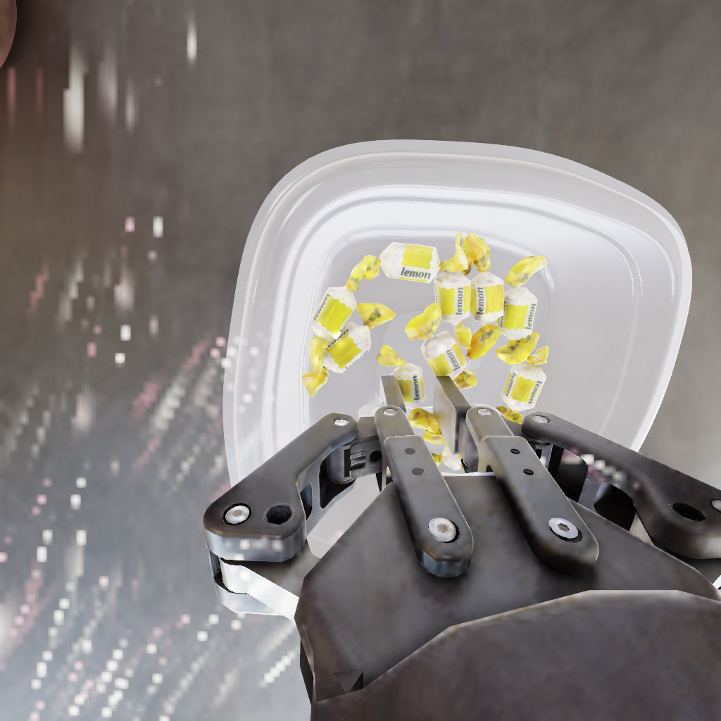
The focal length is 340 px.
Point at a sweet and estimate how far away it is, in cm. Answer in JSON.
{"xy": [358, 346], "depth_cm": 15.4}
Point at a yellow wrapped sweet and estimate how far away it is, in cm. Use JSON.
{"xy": [527, 393], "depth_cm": 17.6}
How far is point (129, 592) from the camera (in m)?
0.20
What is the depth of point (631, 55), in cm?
14.4
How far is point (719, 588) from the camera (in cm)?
8.2
